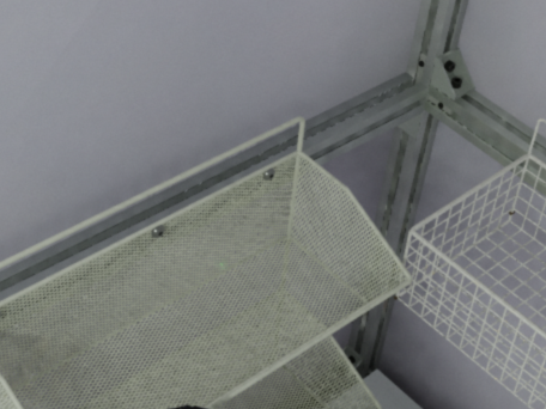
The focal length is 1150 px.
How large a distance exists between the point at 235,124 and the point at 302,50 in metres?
0.08

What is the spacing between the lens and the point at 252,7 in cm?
85.0

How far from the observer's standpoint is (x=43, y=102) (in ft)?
2.50

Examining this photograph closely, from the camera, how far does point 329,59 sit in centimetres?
95.9

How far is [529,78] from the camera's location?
3.215 feet

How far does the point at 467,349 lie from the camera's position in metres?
1.21

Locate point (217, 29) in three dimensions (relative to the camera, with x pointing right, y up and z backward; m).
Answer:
(-0.041, 0.128, -0.838)

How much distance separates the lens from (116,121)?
0.82 m

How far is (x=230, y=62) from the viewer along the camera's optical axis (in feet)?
2.86

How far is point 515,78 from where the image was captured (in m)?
0.99

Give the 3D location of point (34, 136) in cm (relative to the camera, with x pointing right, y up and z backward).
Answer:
(-16.1, 4.6, -77.5)

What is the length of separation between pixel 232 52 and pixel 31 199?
187 millimetres

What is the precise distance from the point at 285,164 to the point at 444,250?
28.6cm

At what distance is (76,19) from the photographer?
2.421 ft

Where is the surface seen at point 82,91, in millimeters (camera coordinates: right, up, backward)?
(-129, 77, -780)
